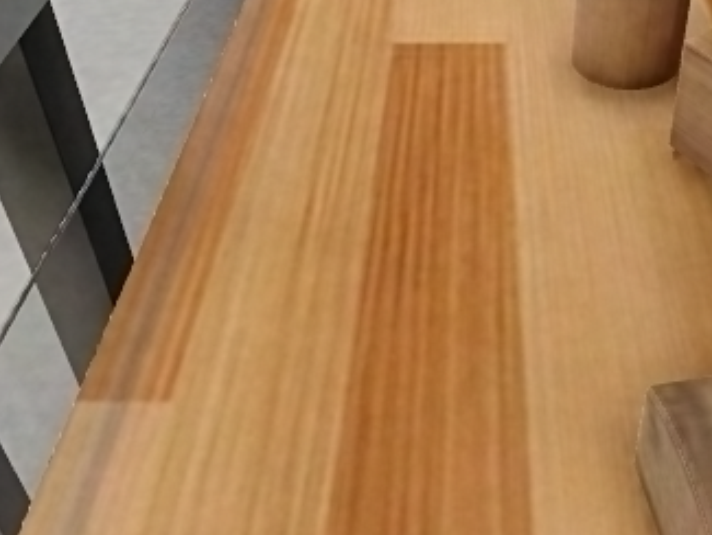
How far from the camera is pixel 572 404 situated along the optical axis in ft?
0.507

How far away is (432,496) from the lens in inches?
5.76

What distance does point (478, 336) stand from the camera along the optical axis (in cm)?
16.7

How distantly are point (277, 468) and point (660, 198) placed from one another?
3.75 inches

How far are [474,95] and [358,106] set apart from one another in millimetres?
29

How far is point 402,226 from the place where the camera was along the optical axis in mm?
190

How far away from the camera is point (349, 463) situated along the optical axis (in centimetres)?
15.2

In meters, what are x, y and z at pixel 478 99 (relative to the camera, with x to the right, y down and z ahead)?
(0.030, -0.041, 0.219)

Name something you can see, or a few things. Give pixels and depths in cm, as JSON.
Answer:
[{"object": "plain wooden cylinder", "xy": [645, 14], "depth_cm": 20.0}]

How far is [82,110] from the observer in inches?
19.86

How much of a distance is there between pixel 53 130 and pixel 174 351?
0.333 m

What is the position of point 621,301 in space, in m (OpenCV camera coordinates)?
(0.050, 0.006, 0.169)

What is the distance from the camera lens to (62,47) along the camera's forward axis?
1.569 ft

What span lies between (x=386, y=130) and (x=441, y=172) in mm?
20

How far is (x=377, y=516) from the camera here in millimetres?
145
